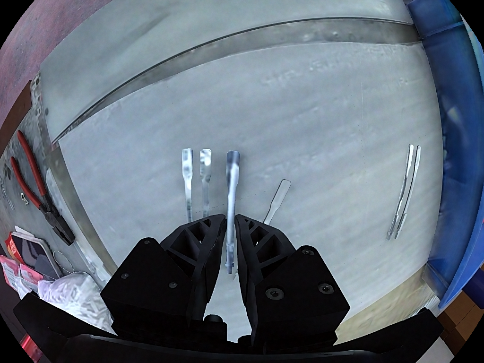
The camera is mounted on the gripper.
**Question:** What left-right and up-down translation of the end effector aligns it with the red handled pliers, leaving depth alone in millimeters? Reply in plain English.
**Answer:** 194 millimeters to the left and 31 millimeters down in the end effector's frame.

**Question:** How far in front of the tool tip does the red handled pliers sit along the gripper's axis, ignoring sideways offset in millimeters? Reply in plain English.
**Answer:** I'd say 7 millimeters.

